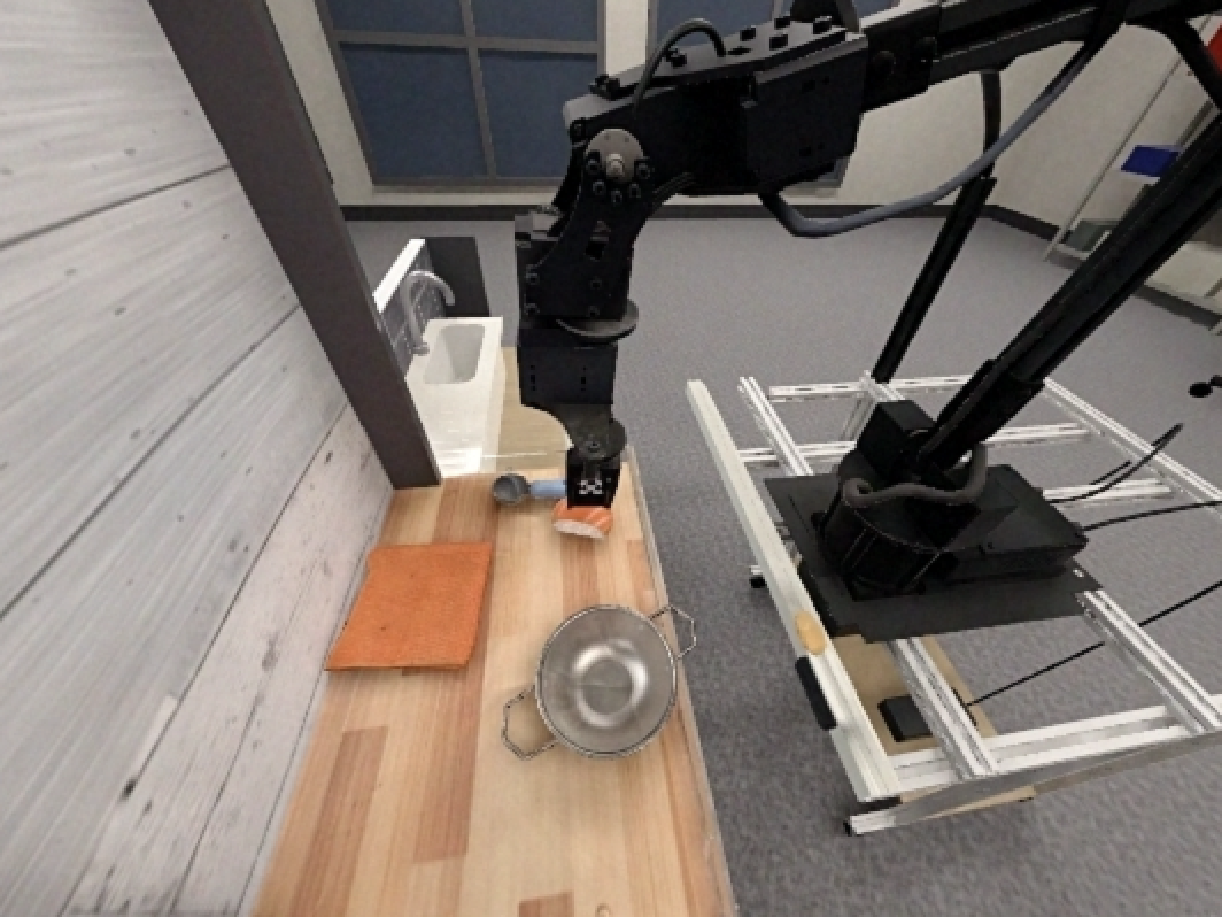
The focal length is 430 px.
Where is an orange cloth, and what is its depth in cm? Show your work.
Location: (435, 610)
Opposite edges: (407, 544), (407, 668)
Size in the image = 668 - 544 = 124 px
Physical size ~ 10.5 cm
Distance from the camera = focal length * physical size / size in the image = 430 * 10.5 / 124 = 36.4 cm
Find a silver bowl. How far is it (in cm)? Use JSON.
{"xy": [616, 681], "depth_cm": 31.6}
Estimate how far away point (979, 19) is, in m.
0.134
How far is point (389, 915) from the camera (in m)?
0.228
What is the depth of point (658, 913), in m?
0.232
